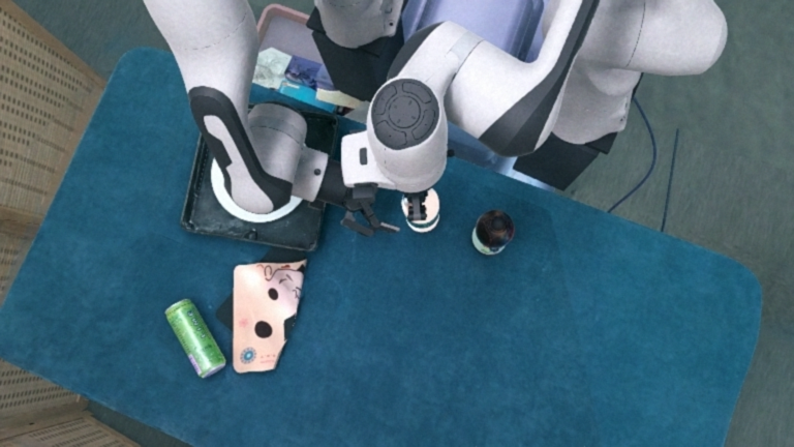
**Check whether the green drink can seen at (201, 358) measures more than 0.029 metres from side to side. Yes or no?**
yes

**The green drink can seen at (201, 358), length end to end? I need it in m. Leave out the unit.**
0.150

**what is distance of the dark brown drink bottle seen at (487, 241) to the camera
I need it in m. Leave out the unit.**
1.052

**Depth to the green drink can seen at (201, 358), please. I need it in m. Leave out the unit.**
1.145

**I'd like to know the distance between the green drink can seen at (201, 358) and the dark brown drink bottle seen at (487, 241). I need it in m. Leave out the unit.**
0.572

